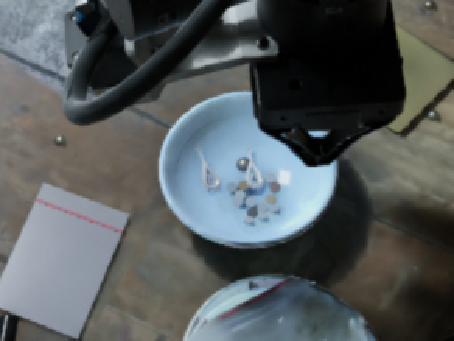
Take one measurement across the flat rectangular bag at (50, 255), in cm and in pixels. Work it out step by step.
True size ≈ 5.0 cm
Edges: (17, 241), (103, 278)
Apparent size = √((103 - 17)² + (278 - 241)²) = 94 px
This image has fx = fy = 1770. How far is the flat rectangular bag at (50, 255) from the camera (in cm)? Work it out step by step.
Depth = focal length × true size / apparent size = 1770 × 5.0 / 94 = 94.1 cm
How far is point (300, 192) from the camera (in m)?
0.92
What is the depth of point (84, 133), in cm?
95.6
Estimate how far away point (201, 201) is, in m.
0.92
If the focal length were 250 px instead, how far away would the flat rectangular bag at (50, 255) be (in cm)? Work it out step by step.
Depth = focal length × true size / apparent size = 250 × 5.0 / 94 = 13.3 cm
